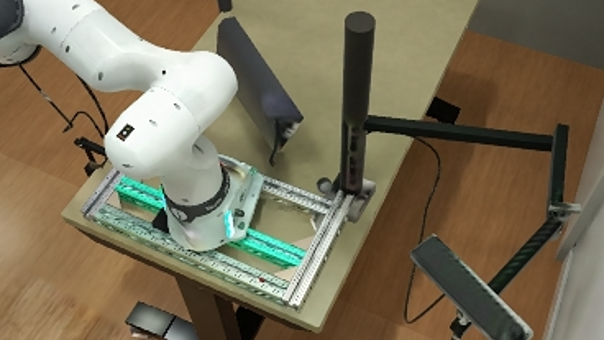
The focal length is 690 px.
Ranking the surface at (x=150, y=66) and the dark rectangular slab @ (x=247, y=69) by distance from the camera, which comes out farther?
The dark rectangular slab @ (x=247, y=69).

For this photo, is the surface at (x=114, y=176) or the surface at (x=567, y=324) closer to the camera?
The surface at (x=114, y=176).

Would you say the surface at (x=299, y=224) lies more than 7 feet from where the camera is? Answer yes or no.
No.

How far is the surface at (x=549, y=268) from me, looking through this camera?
Roughly 7.1 feet.

